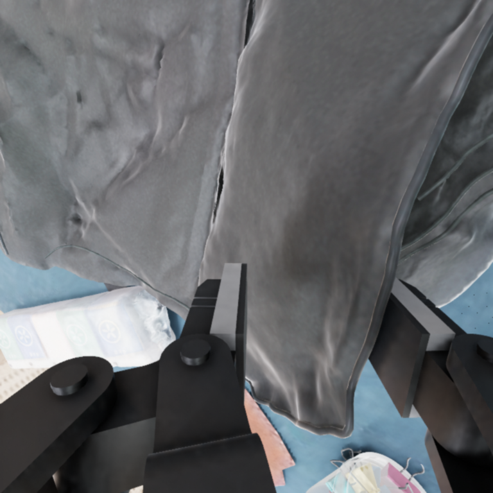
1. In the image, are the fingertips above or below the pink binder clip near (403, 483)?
above
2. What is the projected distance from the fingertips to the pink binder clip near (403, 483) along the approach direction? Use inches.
3.5
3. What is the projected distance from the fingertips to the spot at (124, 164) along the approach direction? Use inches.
7.9
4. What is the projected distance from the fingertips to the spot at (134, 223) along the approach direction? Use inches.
6.7
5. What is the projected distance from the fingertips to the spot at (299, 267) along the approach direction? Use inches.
0.6
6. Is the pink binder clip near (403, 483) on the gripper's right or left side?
right
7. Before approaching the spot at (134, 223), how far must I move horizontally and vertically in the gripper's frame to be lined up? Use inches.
4.4 left / 1.0 down
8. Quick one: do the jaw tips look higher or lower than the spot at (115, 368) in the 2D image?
higher
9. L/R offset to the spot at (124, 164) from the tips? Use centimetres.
12.5 left
